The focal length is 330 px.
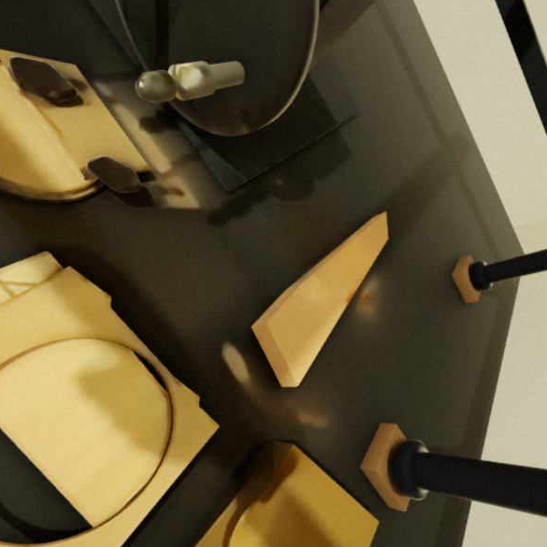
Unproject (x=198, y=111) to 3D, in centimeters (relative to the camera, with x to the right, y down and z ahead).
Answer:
(-4.7, -10.5, 23.0)

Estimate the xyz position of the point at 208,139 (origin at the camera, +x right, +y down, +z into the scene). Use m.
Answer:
(-0.048, -0.102, 0.269)

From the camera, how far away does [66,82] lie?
0.203m

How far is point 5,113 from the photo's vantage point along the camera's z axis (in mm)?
191

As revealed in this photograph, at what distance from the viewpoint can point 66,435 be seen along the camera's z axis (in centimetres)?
15.7

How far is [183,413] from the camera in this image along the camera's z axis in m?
0.186

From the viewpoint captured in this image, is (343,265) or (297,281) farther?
(343,265)

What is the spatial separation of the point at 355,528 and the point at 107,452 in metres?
0.175

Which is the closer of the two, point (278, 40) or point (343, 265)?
point (278, 40)

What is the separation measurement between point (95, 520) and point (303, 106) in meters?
0.372

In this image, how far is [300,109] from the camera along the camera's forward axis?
1.154 feet

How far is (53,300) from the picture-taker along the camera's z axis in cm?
16.7

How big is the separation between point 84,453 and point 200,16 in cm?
23.1

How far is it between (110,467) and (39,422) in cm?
3.9

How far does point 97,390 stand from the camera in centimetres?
16.9

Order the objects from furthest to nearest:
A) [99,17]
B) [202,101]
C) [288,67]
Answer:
[99,17] > [202,101] > [288,67]

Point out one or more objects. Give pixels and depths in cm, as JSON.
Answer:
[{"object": "wooden wedge", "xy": [290, 319], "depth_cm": 24.7}, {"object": "wooden board", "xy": [95, 449], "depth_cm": 16.1}, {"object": "wooden block", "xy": [294, 525], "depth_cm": 19.0}]

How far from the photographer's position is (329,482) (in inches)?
8.39
